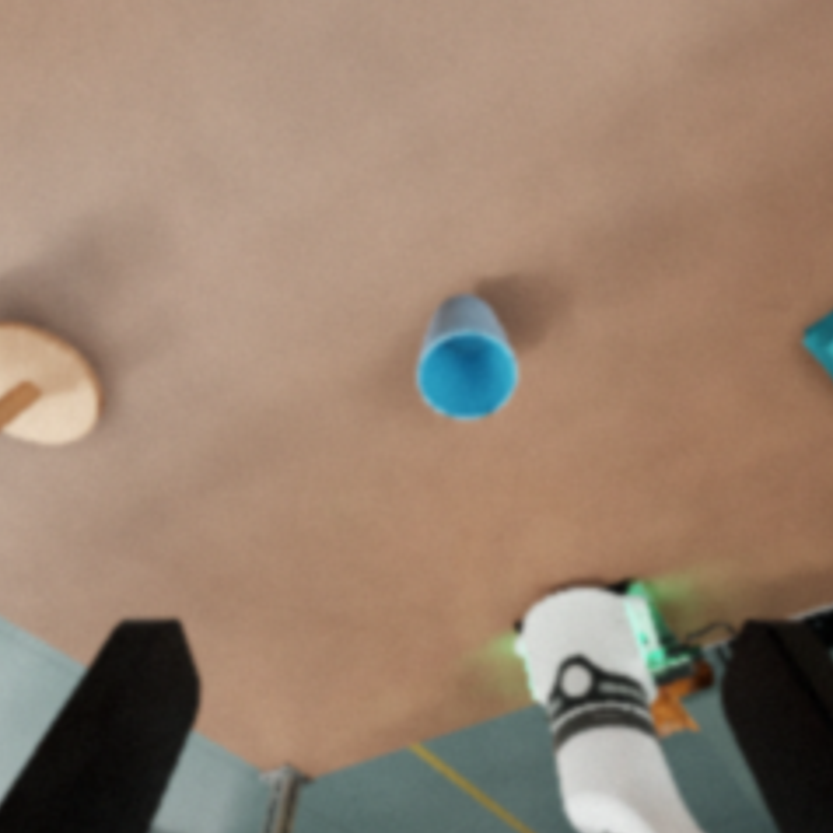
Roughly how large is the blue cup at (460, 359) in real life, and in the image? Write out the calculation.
Physical size ≈ 9.4 cm
Endpoints: (437, 312), (487, 412)
Size in pixels = √((487 − 437)² + (412 − 312)²) = 112 px
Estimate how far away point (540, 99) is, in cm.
41.2
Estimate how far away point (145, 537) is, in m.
0.662
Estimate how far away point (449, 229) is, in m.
0.464
